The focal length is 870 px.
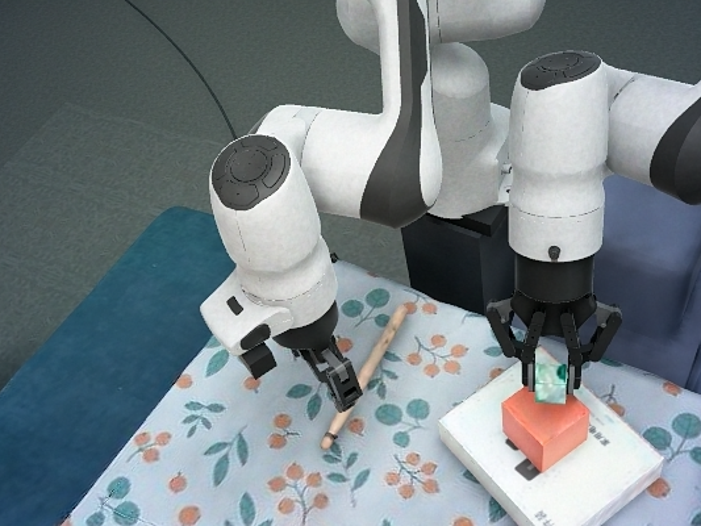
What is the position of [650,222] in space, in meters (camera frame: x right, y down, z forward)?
(0.425, -0.057, 1.239)

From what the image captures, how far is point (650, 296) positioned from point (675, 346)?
0.115m

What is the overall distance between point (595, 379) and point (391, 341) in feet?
0.884

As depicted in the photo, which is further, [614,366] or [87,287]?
[87,287]

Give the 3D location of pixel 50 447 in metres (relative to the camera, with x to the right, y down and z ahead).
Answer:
(-0.408, 0.251, 1.177)

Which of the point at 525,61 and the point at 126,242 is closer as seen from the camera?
the point at 126,242

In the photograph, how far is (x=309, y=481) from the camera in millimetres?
1083

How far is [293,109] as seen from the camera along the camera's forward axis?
0.800m

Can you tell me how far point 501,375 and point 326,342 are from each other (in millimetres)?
301

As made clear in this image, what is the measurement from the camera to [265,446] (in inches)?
44.27

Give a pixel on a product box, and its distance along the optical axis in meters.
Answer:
(521, 520), 0.984 meters

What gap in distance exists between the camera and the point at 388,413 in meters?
1.126

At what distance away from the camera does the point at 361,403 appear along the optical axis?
3.747ft

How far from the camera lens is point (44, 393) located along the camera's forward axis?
48.64 inches

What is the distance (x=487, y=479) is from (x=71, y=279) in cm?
167.8

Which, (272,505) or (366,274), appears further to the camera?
(366,274)

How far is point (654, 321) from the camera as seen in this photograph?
1290mm

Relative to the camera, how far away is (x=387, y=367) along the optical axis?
117.0 cm
